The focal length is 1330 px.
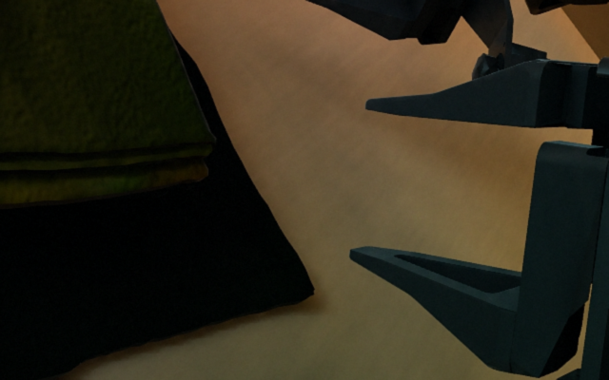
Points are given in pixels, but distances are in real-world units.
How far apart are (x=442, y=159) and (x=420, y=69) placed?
82 millimetres

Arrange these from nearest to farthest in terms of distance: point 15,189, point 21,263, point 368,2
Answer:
point 15,189 < point 21,263 < point 368,2

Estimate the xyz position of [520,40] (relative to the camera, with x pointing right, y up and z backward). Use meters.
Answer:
(0.178, 0.124, -1.096)

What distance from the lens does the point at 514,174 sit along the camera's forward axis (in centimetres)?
92.3

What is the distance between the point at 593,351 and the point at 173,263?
8.66 inches

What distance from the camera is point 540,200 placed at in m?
0.395

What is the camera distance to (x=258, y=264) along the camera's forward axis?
60.7 cm

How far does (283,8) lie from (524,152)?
0.259 m

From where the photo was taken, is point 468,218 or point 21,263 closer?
point 21,263

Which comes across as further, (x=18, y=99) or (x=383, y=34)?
(x=383, y=34)

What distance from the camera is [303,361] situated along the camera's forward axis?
1.969ft

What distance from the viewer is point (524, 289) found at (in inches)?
15.68

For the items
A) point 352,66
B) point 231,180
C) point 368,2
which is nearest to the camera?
point 231,180

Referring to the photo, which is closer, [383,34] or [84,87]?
[84,87]

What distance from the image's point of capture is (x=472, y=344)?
0.412 meters

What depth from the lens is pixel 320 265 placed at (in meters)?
0.657

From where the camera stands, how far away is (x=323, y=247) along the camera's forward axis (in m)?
0.669

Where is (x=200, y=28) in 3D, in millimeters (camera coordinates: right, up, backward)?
(-55, 85, -696)

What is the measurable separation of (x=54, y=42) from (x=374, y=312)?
245 mm

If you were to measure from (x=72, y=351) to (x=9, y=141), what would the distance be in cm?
8.3

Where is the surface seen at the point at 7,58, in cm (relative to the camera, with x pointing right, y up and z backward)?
(-10.6, 4.7, -47.3)

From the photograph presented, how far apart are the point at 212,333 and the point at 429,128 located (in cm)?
33.2

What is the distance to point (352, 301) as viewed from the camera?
0.662 meters
